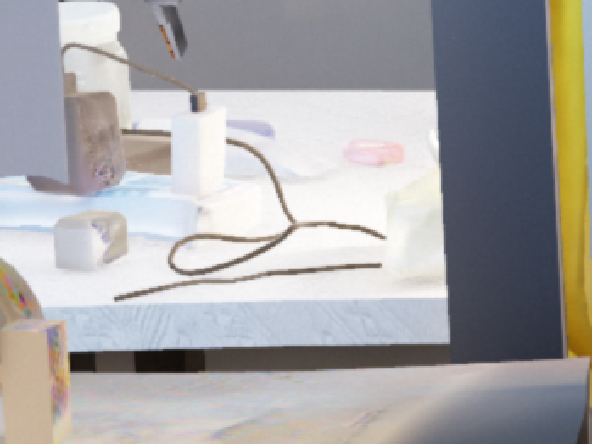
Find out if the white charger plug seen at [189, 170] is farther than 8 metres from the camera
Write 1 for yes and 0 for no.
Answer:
0
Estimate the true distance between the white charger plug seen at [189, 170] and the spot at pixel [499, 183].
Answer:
Just about 0.4 metres.
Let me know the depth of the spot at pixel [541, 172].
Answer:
4.3 metres or so.
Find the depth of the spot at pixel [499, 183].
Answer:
It's about 4.3 metres away.
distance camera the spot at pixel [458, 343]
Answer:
Close to 4.3 metres.
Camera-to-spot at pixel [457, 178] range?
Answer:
Somewhere near 4.3 metres.
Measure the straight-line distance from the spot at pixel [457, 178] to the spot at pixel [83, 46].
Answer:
Somewhere around 0.4 metres.
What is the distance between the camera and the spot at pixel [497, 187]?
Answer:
4.3 metres from the camera.
